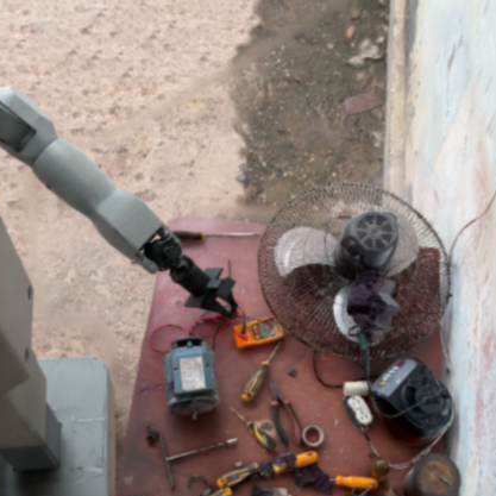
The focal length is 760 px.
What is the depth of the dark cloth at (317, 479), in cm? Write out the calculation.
True span ≈ 8.3 cm
Opposite edges: (296, 473), (334, 484)
Span in the image = √((334 - 296)² + (484 - 473)²) = 40 px
Depth = focal length × true span / span in the image = 760 × 8.3 / 40 = 157.7 cm
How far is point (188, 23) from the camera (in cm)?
307.6
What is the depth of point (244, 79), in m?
2.977
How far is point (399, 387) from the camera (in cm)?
161.4
